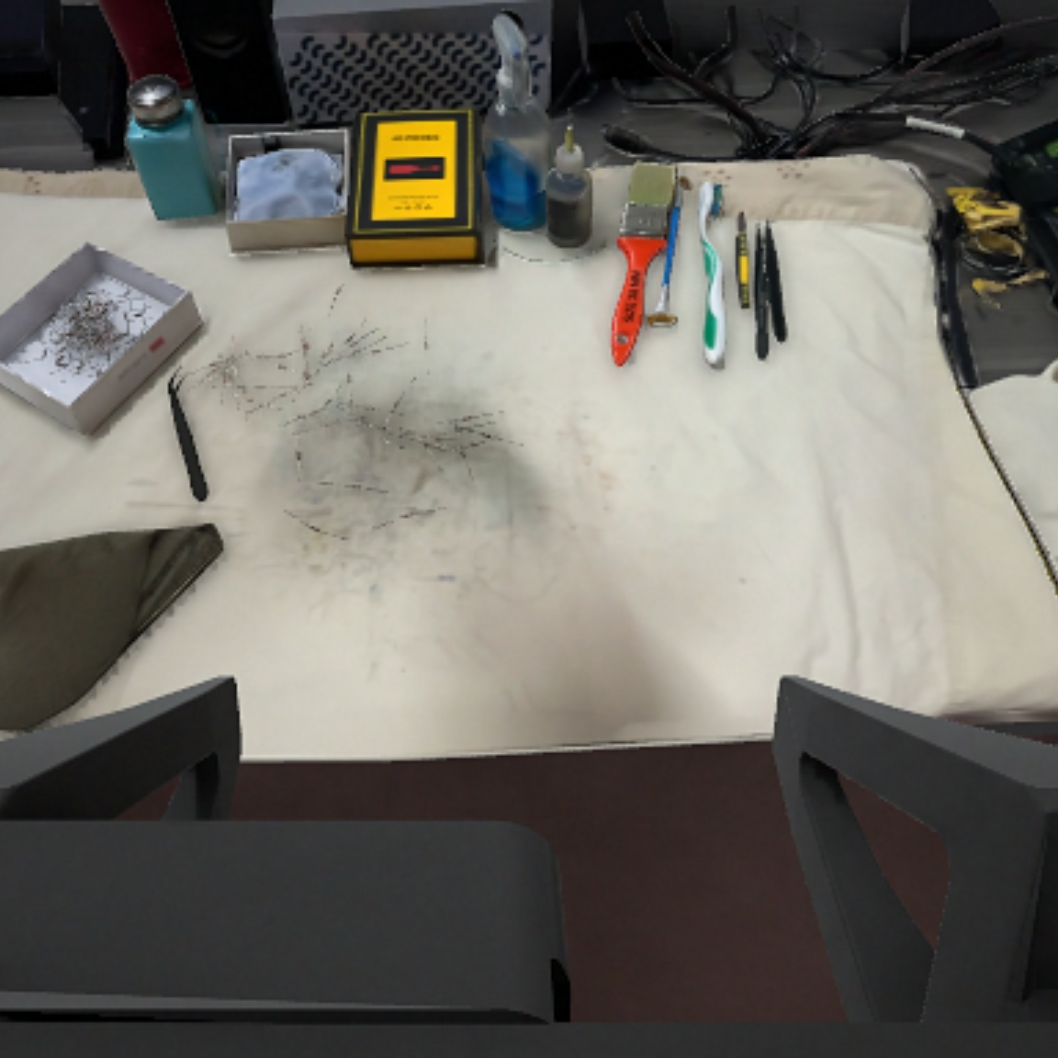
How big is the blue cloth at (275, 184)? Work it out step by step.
Physical span ≈ 8.2 cm
Endpoints: (236, 184), (335, 184)
Apparent span = 335 - 236 = 99 px
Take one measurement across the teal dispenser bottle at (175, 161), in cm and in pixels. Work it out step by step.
Physical span ≈ 5.9 cm
Endpoints: (137, 174), (209, 151)
Apparent span = sqrt((209 - 137)^2 + (174 - 151)^2) = 76 px
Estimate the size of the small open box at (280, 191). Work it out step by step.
Physical span ≈ 10.1 cm
Endpoints: (225, 191), (346, 191)
Apparent span = 346 - 225 = 121 px
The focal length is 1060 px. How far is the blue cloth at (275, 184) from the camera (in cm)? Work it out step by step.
Distance = focal length * physical span / apparent span = 1060 * 8.2 / 99 = 87.8 cm
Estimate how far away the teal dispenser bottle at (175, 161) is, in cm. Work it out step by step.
Distance = focal length * physical span / apparent span = 1060 * 5.9 / 76 = 82.3 cm
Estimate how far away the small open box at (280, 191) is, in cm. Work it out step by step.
Distance = focal length * physical span / apparent span = 1060 * 10.1 / 121 = 88.5 cm
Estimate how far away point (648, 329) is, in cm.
81.8
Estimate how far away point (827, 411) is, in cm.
77.2
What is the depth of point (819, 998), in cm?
125.7
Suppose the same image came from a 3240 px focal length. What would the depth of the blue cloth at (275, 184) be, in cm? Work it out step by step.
Distance = focal length * physical span / apparent span = 3240 * 8.2 / 99 = 268.4 cm
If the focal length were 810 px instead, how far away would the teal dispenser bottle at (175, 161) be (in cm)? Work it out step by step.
Distance = focal length * physical span / apparent span = 810 * 5.9 / 76 = 62.9 cm
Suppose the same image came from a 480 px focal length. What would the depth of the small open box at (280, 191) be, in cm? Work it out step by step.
Distance = focal length * physical span / apparent span = 480 * 10.1 / 121 = 40.1 cm
